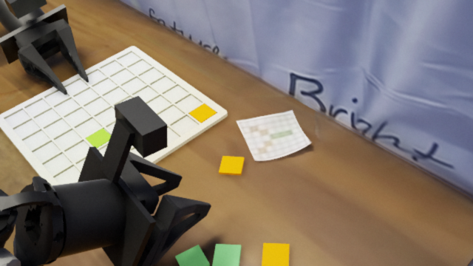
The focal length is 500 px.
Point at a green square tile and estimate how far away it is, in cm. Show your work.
Pixel: (96, 137)
Edges: (90, 143), (107, 133)
Apparent size = sqrt((107 - 90)^2 + (143 - 133)^2) = 20 px
True size ≈ 2.5 cm
Distance from the camera = focal length * true size / apparent size = 500 * 2.5 / 20 = 62.5 cm
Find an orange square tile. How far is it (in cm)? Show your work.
Pixel: (233, 168)
Edges: (220, 164), (243, 166)
Apparent size = sqrt((243 - 220)^2 + (166 - 164)^2) = 23 px
True size ≈ 2.7 cm
Distance from the camera = focal length * true size / apparent size = 500 * 2.7 / 23 = 58.7 cm
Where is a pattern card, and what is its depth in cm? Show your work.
Pixel: (268, 143)
Edges: (246, 141), (302, 131)
Apparent size = sqrt((302 - 246)^2 + (141 - 131)^2) = 57 px
True size ≈ 7.0 cm
Distance from the camera = focal length * true size / apparent size = 500 * 7.0 / 57 = 61.4 cm
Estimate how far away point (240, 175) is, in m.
0.573
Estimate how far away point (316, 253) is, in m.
0.492
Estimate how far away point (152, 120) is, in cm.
38.8
